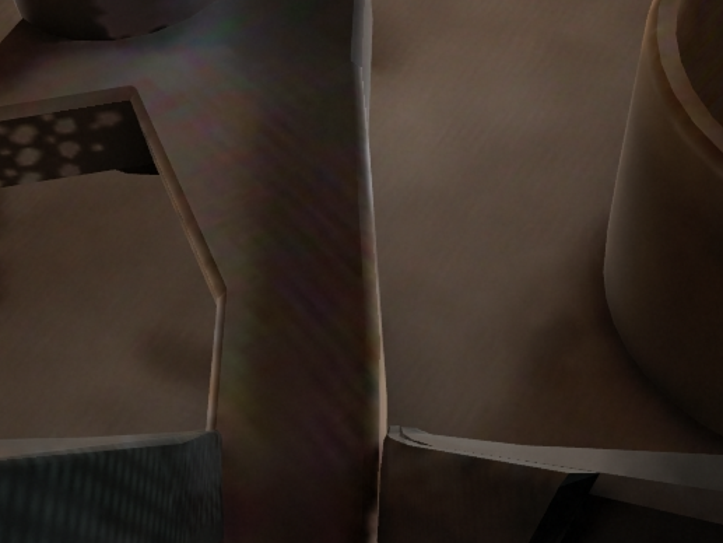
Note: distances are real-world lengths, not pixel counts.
Checking: how far is the point at (364, 119) from the point at (341, 210)?
Answer: roughly 1.4 cm
the point at (364, 119) vs the point at (318, 364), which is further away
Answer: The point at (364, 119), I'd say.
Out of the point at (341, 210) and the point at (7, 44), which one is the farther away?
Answer: The point at (7, 44) is farther.
From where this photo was taken, how far away is the point at (224, 266)?
Answer: About 8.6 cm.
Along the viewing direction, how far away is the point at (252, 388)?
Answer: It's roughly 7.8 cm from the lens.
depth of the point at (224, 100)
Answer: 10.1 cm or so.
